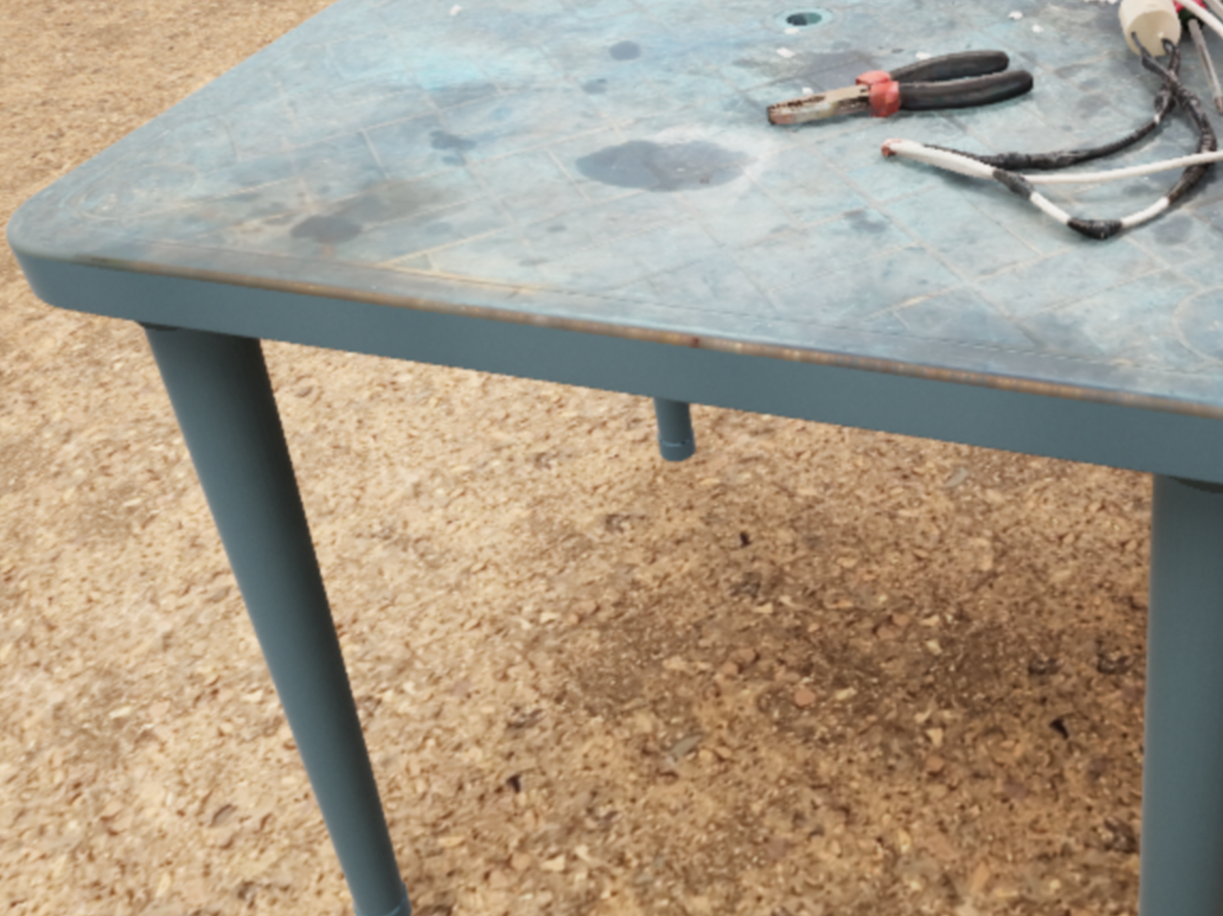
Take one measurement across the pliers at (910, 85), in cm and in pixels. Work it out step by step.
Actual span ≈ 15.0 cm
Edges: (789, 99), (1030, 72)
Apparent span = sqrt((1030 - 789)^2 + (99 - 72)^2) = 243 px
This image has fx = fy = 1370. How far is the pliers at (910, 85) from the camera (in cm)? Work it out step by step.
Distance from the camera = focal length * actual span / apparent span = 1370 * 15.0 / 243 = 84.6 cm
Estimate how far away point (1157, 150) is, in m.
0.783
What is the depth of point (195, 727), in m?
1.462
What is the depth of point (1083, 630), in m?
1.469
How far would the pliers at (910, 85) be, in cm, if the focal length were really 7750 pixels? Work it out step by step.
Distance from the camera = focal length * actual span / apparent span = 7750 * 15.0 / 243 = 478.4 cm
